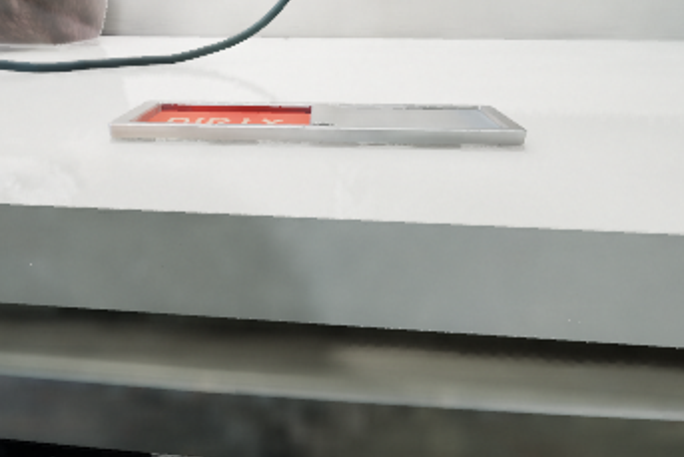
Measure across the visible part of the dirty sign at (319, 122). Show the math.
True span ~ 17.5 cm
Edge pixels: (115, 119), (518, 125)
Apparent span = sqrt((518 - 115)**2 + (125 - 119)**2) = 403 px
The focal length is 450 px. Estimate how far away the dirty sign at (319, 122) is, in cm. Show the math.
Distance = focal length * true span / apparent span = 450 * 17.5 / 403 = 19.5 cm
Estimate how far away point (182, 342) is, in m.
0.15
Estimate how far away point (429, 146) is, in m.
0.19
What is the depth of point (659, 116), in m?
0.23
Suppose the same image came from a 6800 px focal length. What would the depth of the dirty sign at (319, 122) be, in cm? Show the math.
Distance = focal length * true span / apparent span = 6800 * 17.5 / 403 = 295.3 cm
